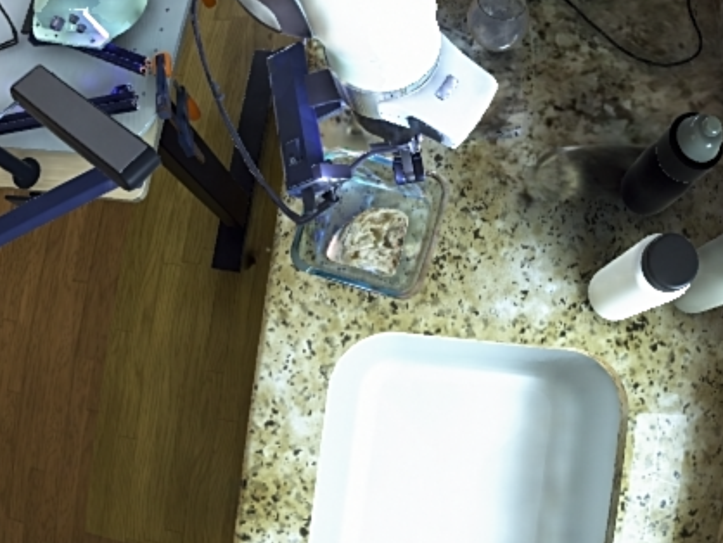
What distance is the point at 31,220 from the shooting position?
23.79 inches

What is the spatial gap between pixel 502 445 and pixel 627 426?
0.889 feet

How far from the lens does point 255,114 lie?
1808 millimetres

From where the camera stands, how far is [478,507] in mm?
990

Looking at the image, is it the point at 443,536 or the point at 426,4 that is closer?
the point at 426,4

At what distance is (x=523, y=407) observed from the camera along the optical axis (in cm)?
101.1

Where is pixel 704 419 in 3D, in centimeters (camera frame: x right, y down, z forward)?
(44.5, 19.7, 76.0)

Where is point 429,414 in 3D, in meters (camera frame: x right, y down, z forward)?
(0.108, 0.227, 1.022)

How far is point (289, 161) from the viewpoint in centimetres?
50.8

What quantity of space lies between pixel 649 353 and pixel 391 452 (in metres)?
0.433

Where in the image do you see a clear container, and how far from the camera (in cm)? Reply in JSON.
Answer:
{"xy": [499, 7], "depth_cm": 86.9}

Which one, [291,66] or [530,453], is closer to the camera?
[291,66]

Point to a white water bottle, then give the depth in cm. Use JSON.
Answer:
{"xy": [620, 287], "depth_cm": 67.3}

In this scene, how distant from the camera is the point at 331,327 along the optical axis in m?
0.821

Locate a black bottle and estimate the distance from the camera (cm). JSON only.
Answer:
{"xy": [639, 184], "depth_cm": 74.3}

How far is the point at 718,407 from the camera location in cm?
76.1

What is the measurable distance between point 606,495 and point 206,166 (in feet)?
3.392

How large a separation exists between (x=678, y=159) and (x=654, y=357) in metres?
0.274

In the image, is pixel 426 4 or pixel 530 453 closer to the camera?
pixel 426 4

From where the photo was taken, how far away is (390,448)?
101.5 cm
